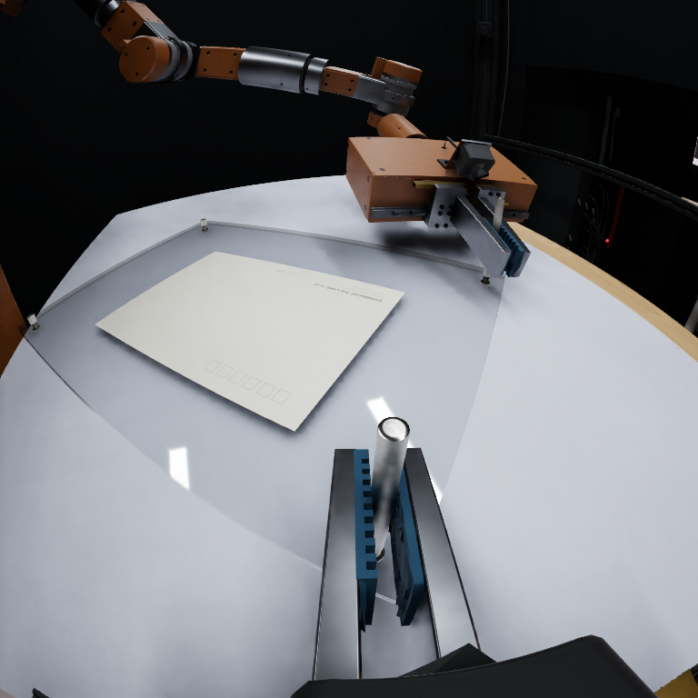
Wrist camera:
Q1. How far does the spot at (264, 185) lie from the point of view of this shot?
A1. About 55.4 cm from the camera.

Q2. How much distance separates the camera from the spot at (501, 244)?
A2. Approximately 21.0 cm.

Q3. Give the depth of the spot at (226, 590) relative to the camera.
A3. Around 9.1 cm.

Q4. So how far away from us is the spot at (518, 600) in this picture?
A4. 8.6 cm.

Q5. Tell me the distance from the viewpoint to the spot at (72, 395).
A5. Approximately 15.7 cm.

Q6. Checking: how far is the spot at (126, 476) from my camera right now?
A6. Roughly 12.2 cm.

